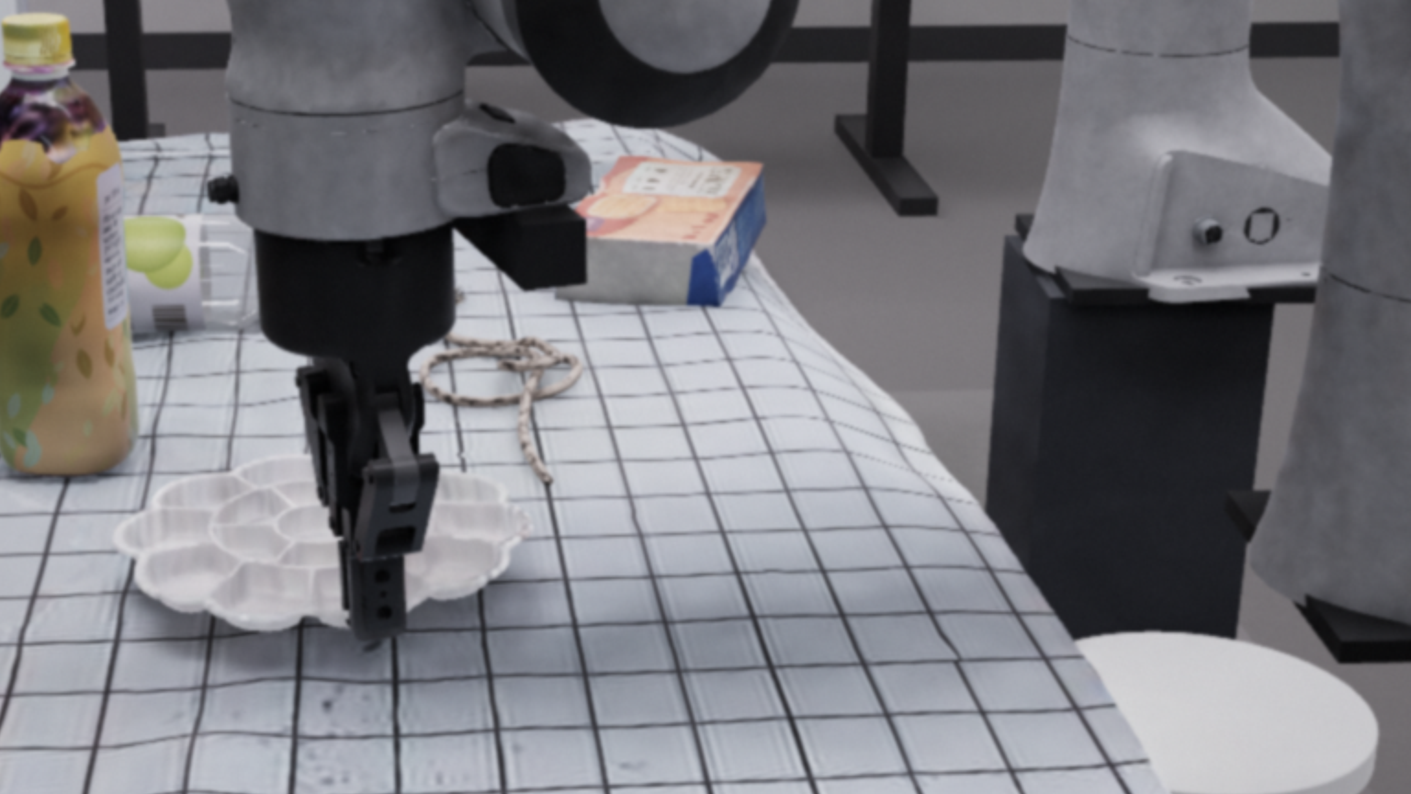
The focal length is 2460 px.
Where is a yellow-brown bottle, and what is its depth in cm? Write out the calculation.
Location: (89, 425)
Opposite edges: (41, 64), (67, 477)
Size in pixels = √((67 - 41)² + (477 - 64)²) = 414 px
True size ≈ 19.6 cm
Depth = focal length · true size / size in pixels = 2460 · 19.6 / 414 = 116.5 cm
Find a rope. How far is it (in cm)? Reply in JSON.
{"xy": [552, 353], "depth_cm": 133.1}
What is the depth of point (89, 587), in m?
1.081
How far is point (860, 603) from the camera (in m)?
1.075
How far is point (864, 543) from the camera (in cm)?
113.7
